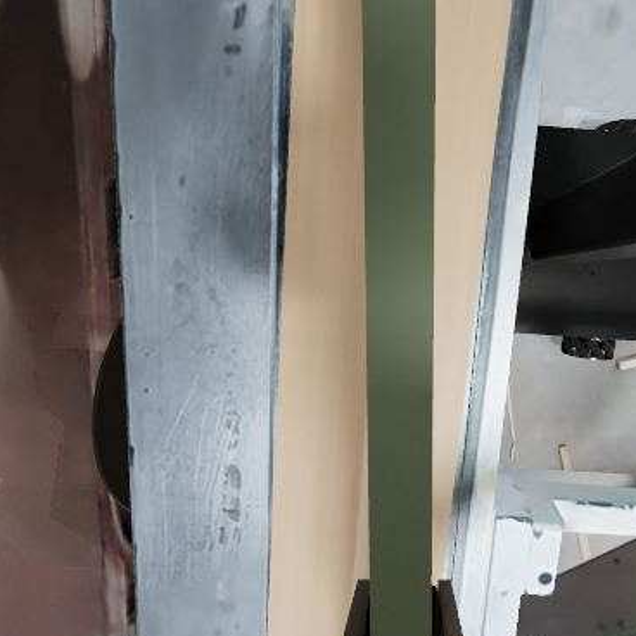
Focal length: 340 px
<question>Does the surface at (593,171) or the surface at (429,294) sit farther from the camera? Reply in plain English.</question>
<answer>Of the surface at (593,171) and the surface at (429,294), the one farther from the camera is the surface at (593,171).</answer>
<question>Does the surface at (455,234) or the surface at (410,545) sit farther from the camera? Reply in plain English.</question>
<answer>Of the surface at (455,234) and the surface at (410,545), the one farther from the camera is the surface at (455,234).</answer>
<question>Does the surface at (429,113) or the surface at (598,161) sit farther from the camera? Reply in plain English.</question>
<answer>Of the surface at (429,113) and the surface at (598,161), the one farther from the camera is the surface at (598,161).</answer>
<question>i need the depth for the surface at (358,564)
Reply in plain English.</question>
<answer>From the look of it, the surface at (358,564) is 32.2 centimetres from the camera.</answer>
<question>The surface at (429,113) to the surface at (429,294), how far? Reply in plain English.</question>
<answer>Taking depth into account, the surface at (429,113) and the surface at (429,294) are 3.8 centimetres apart.</answer>
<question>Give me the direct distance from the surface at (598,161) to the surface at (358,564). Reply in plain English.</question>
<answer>In the real scene, the surface at (598,161) and the surface at (358,564) are separated by 103.3 centimetres, point to point.</answer>
